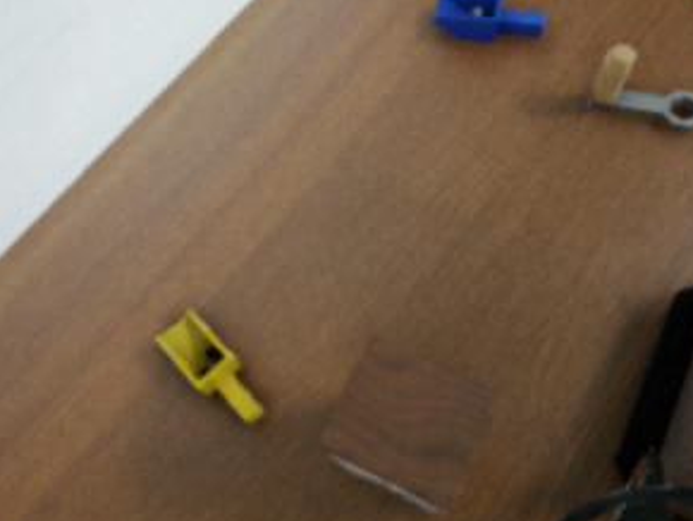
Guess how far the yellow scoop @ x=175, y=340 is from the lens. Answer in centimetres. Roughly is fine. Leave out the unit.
39
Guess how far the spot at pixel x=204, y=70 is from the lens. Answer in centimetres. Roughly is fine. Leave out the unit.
49
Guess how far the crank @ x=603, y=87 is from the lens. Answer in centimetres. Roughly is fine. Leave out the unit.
42
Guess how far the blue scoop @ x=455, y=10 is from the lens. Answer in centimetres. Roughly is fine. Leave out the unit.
48
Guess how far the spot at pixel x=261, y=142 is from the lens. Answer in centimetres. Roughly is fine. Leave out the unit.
46
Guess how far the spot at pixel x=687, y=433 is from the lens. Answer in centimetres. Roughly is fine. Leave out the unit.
31
